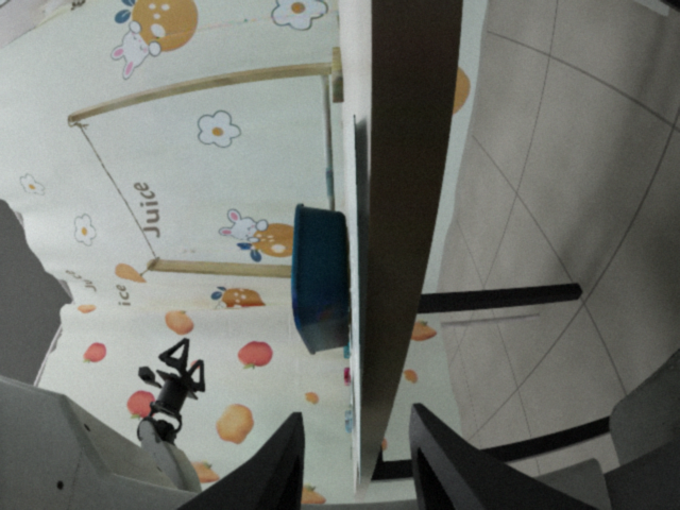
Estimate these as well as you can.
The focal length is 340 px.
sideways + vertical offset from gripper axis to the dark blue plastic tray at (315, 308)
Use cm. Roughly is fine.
Left 3 cm and down 8 cm

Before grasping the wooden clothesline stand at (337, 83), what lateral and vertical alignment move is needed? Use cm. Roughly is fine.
Left 1 cm and up 16 cm

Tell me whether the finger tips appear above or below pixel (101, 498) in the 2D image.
Above

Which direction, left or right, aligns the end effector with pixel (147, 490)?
Left

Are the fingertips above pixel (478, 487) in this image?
Yes

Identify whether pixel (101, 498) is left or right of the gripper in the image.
Left

